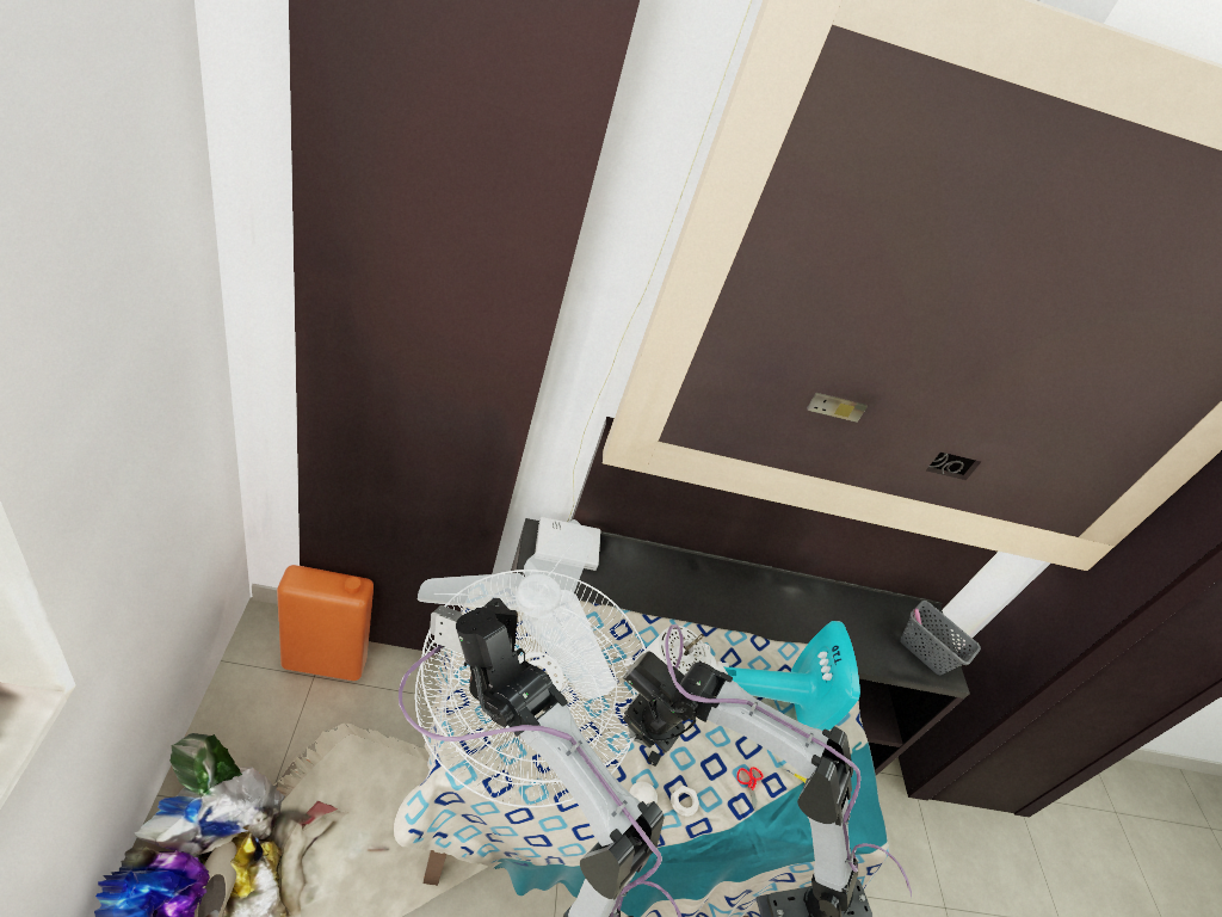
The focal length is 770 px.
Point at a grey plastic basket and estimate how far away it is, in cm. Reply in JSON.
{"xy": [936, 662], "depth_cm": 206.7}
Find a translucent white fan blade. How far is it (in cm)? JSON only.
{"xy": [553, 588], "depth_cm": 130.6}
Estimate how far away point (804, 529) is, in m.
2.084
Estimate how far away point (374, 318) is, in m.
1.563
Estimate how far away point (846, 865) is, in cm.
130.1
